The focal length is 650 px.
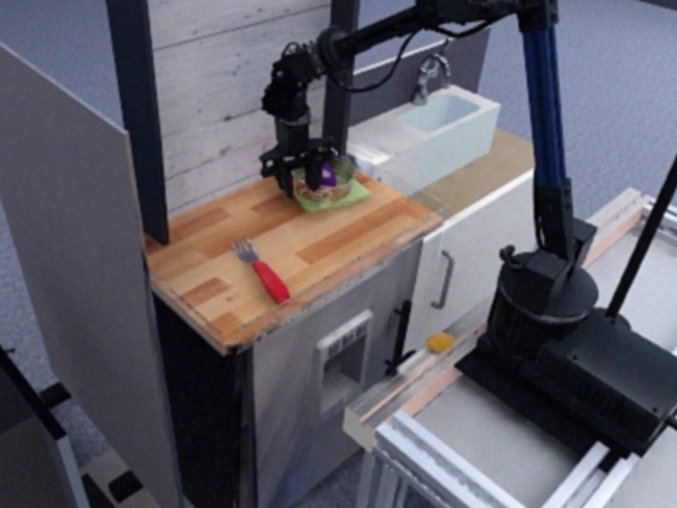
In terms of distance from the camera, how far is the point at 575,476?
0.61m

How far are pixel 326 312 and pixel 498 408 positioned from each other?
252 millimetres

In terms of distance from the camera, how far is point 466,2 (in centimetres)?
52.0

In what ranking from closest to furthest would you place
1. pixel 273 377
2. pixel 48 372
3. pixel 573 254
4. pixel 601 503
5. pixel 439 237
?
pixel 601 503, pixel 573 254, pixel 273 377, pixel 439 237, pixel 48 372

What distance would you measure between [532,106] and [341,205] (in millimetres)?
390

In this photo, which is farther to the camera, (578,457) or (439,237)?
(439,237)

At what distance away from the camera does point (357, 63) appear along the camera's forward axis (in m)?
2.66

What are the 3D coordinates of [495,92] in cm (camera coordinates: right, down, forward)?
(59.9, -61.7, 251.9)

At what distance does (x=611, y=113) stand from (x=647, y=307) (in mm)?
1788

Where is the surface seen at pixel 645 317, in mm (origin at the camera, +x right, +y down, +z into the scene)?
(391, 82, 846)

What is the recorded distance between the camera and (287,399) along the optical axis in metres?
0.89

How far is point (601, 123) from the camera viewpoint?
7.766 feet

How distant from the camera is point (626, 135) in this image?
2305 millimetres

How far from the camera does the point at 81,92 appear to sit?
228.9 centimetres

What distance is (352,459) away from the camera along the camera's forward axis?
46.89 inches

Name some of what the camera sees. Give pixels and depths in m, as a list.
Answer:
- green cloth (357, 191): 0.941 m
- fork (261, 268): 0.784 m

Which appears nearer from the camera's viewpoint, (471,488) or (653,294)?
(471,488)

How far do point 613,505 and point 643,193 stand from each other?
5.191ft
